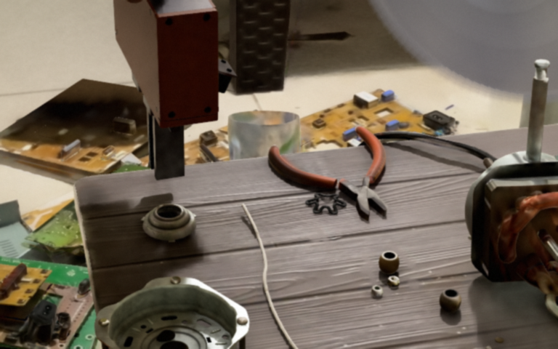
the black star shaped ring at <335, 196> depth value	0.976 metres
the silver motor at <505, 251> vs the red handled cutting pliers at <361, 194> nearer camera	The silver motor
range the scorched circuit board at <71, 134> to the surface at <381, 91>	0.529 metres
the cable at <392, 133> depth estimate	1.053 metres
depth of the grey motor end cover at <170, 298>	0.832 metres
